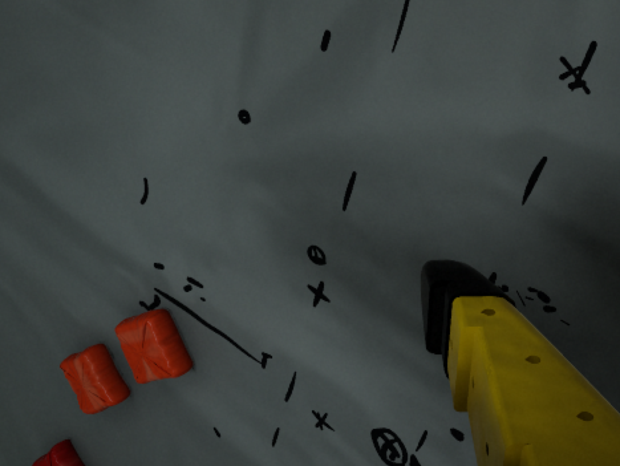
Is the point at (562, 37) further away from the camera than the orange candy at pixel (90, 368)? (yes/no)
No.

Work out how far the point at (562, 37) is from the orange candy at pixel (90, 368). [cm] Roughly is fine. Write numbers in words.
Nineteen centimetres.

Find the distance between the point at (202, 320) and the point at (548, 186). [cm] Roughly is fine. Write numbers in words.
Twelve centimetres.

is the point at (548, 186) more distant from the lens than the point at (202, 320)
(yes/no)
No.

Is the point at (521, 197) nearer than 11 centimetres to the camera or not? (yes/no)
No.

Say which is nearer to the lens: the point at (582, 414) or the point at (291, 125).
The point at (582, 414).

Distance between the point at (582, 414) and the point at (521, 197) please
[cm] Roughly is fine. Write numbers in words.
Nine centimetres.

